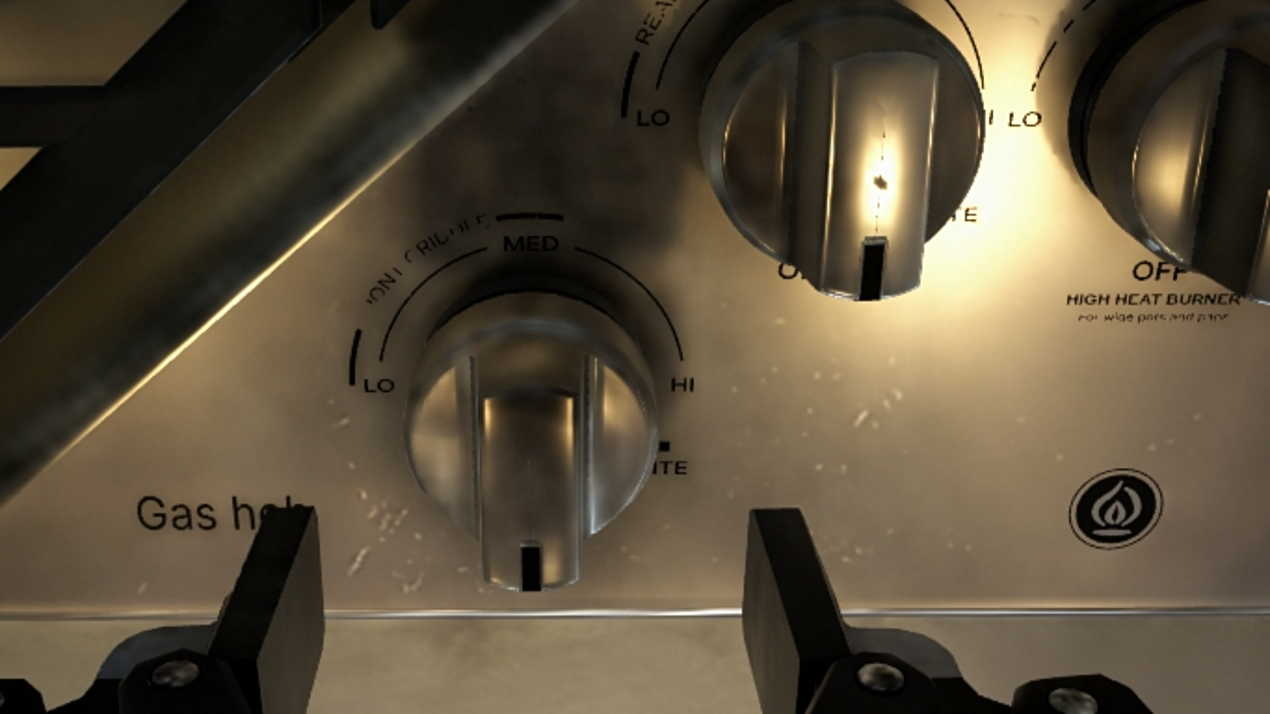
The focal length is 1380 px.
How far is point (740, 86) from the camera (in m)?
0.204
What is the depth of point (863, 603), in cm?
26.7
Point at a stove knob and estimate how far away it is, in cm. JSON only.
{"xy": [551, 398], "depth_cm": 20.6}
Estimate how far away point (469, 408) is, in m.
0.222
